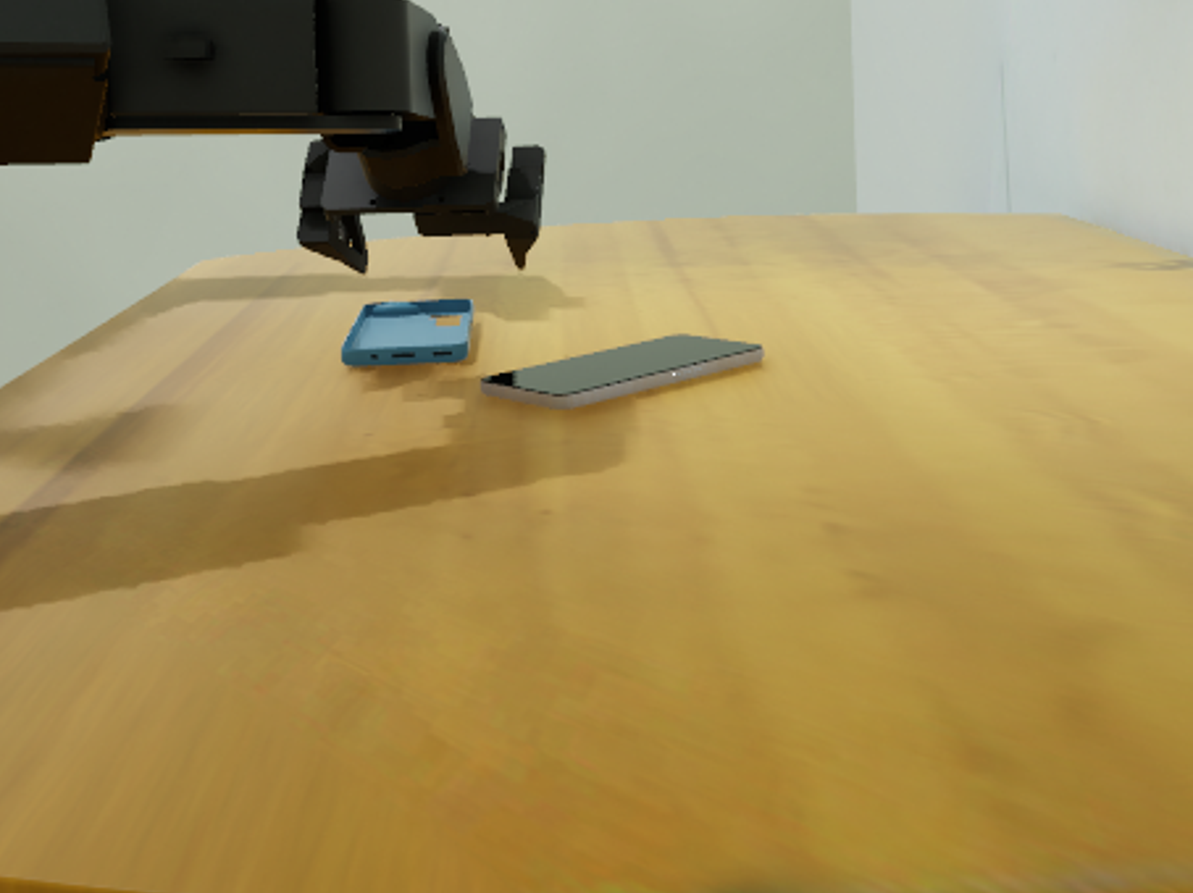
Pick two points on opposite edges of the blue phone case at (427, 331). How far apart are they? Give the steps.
Physical span ~ 8.6 cm
Endpoints: (347, 335), (472, 329)
Span in pixels = sqrt((472 - 347)**2 + (335 - 329)**2) = 125 px
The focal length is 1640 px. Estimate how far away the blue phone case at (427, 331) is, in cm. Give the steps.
Depth = focal length * physical span / span in pixels = 1640 * 8.6 / 125 = 112.8 cm
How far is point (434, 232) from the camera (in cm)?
95.4
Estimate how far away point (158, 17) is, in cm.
76.7
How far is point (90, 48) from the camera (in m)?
0.71
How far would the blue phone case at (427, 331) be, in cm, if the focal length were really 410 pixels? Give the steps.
Depth = focal length * physical span / span in pixels = 410 * 8.6 / 125 = 28.2 cm
